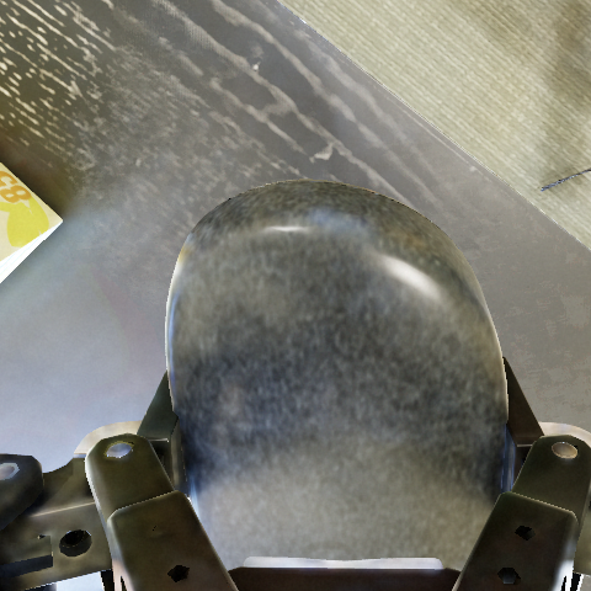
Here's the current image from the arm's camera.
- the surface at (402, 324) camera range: 5.0 inches
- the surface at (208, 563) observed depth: 3.7 inches
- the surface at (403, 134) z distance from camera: 12.0 inches
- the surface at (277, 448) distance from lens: 5.4 inches
